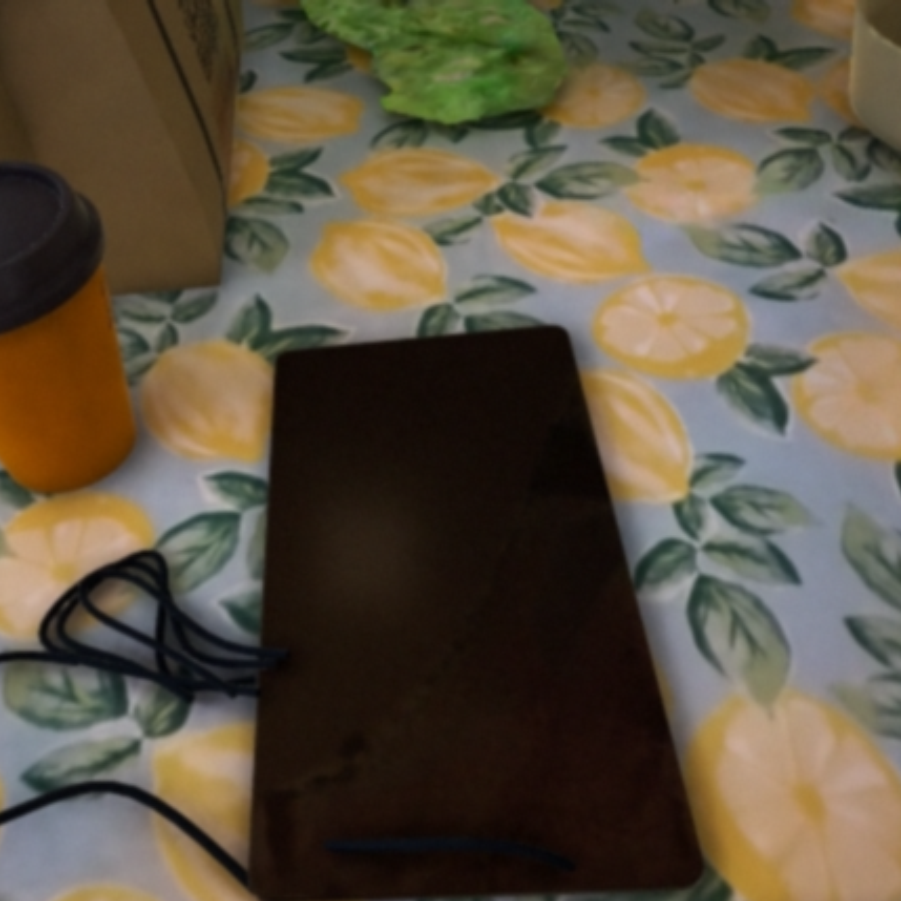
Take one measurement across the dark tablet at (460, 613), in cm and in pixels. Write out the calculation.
Actual size ≈ 14.6 cm
Opposite edges: (260, 621), (638, 607)
Size in the image = √((638 − 260)² + (621 − 607)²) = 378 px
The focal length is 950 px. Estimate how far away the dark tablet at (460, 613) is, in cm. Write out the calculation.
Depth = focal length × actual size ÷ size in the image = 950 × 14.6 ÷ 378 = 36.7 cm
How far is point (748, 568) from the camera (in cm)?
37.9
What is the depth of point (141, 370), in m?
0.49
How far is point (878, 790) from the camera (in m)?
0.32
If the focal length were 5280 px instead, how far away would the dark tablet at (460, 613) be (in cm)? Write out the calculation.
Depth = focal length × actual size ÷ size in the image = 5280 × 14.6 ÷ 378 = 203.9 cm
